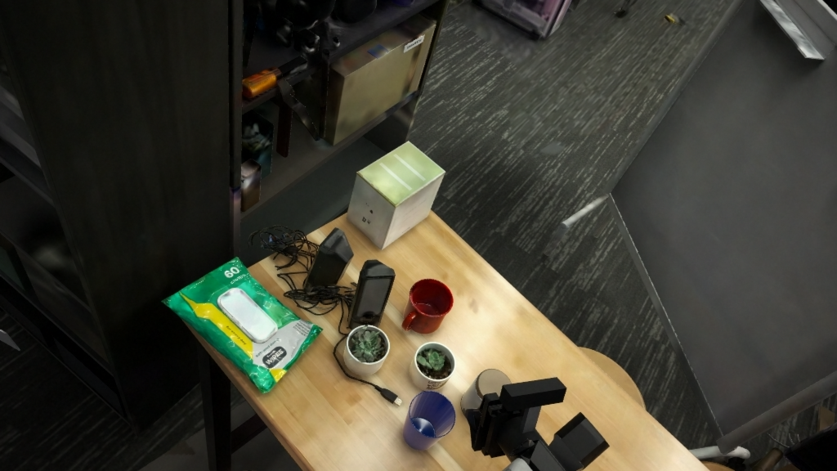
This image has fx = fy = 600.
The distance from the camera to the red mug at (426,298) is 1.259 m.
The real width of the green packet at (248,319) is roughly 0.148 m.
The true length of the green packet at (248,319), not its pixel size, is 0.246 m.
